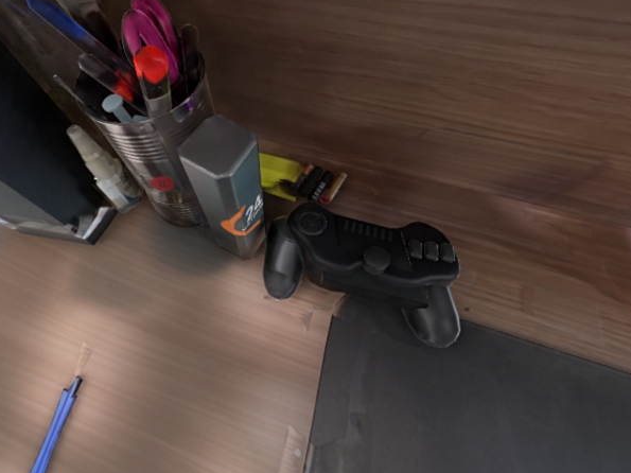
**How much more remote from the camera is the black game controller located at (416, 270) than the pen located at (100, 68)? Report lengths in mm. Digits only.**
129

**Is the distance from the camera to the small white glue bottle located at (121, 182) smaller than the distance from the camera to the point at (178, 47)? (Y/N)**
N

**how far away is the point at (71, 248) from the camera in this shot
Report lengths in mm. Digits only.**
277

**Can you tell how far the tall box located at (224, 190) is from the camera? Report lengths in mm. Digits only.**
172

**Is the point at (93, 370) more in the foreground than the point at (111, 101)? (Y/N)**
N

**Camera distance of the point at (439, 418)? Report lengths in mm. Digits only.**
282

